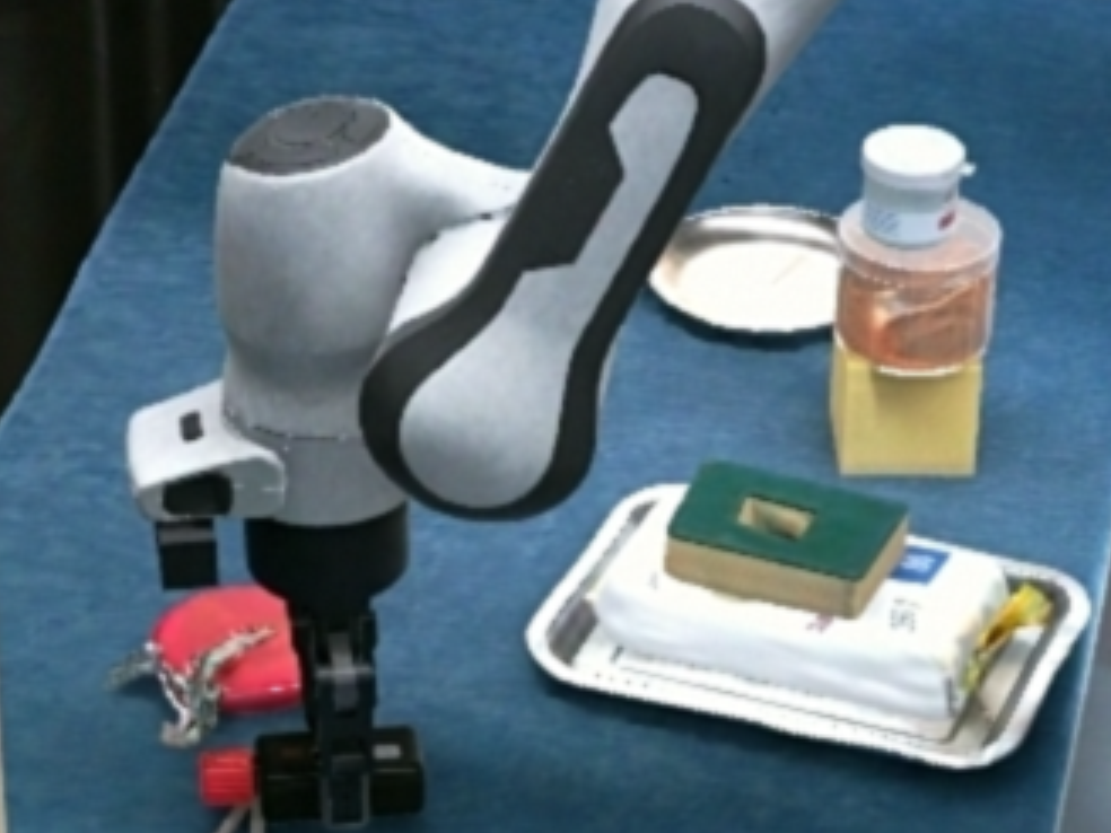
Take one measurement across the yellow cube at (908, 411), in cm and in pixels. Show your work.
Physical size ≈ 8.0 cm
Opposite edges: (830, 405), (978, 417)
Size in pixels = √((978 - 830)² + (417 - 405)²) = 148 px
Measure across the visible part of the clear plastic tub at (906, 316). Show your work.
Physical size ≈ 8.2 cm
Opposite edges: (833, 309), (992, 326)
Size in pixels = √((992 - 833)² + (326 - 309)²) = 160 px
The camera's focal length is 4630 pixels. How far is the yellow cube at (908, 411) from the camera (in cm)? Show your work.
Depth = focal length × physical size / size in pixels = 4630 × 8.0 / 148 = 250.3 cm
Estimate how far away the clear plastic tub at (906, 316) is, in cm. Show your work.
Depth = focal length × physical size / size in pixels = 4630 × 8.2 / 160 = 237.3 cm
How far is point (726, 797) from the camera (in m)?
2.191
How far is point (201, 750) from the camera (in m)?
2.217
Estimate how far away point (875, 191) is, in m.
2.343
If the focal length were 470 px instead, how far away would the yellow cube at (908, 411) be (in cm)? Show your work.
Depth = focal length × physical size / size in pixels = 470 × 8.0 / 148 = 25.4 cm
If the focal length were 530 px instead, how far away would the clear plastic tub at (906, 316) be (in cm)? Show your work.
Depth = focal length × physical size / size in pixels = 530 × 8.2 / 160 = 27.2 cm
